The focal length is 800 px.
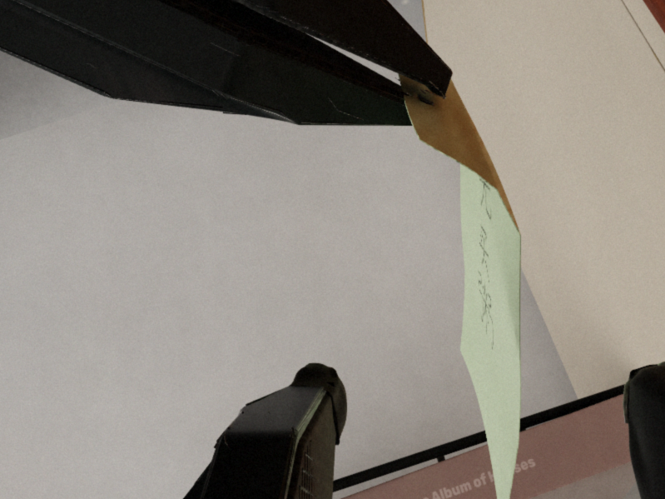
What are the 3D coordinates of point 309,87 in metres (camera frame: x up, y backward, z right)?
(0.021, -0.102, -0.003)

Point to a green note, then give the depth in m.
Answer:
(487, 284), 0.137 m

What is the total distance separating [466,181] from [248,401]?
0.590m

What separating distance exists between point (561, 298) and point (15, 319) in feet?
1.709

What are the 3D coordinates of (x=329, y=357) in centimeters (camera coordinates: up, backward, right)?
(-9.7, -71.4, -0.3)

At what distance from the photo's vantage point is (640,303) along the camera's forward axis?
0.413 meters

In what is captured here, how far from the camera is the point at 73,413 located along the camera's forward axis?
737mm

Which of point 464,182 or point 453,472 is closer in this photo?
point 464,182

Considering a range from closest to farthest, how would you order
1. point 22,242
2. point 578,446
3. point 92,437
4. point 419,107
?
point 419,107
point 578,446
point 92,437
point 22,242

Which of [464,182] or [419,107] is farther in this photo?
[464,182]

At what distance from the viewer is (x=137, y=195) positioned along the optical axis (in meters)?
0.836

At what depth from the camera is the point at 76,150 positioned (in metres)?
0.878

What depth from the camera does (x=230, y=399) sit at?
0.714 meters

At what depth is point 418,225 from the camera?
2.488 feet

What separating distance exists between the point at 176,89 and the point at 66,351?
0.713 m

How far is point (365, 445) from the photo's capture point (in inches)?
26.45

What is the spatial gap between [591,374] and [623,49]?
304 millimetres

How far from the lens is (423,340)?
705 mm
